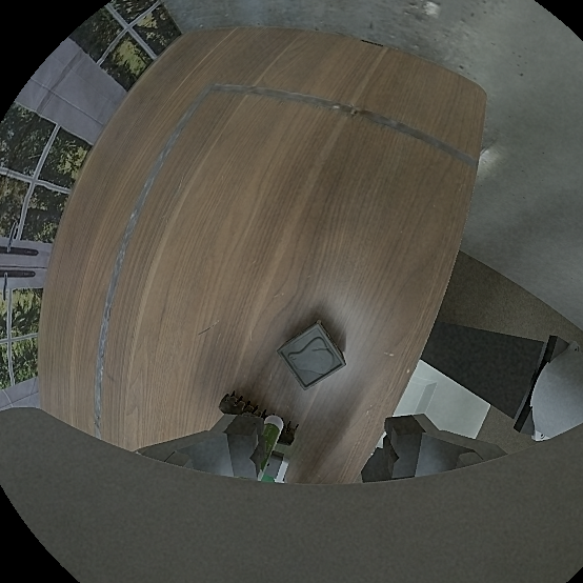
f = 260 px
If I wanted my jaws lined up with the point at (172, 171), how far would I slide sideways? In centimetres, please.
Left by 23.9 centimetres
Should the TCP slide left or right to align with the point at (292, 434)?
Left
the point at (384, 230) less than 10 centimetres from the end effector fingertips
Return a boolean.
False
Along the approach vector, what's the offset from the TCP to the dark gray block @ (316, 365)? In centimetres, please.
17.3 centimetres
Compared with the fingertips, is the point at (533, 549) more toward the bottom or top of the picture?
Bottom
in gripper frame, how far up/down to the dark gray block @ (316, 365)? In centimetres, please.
Down by 1.7 centimetres
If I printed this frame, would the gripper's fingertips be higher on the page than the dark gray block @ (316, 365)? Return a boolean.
False
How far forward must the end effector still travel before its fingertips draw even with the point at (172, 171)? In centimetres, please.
22.7 centimetres
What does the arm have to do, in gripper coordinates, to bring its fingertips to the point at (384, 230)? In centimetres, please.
Right by 7.7 centimetres / up by 14.1 centimetres / forward by 22.4 centimetres
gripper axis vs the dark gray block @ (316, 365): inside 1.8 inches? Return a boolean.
True
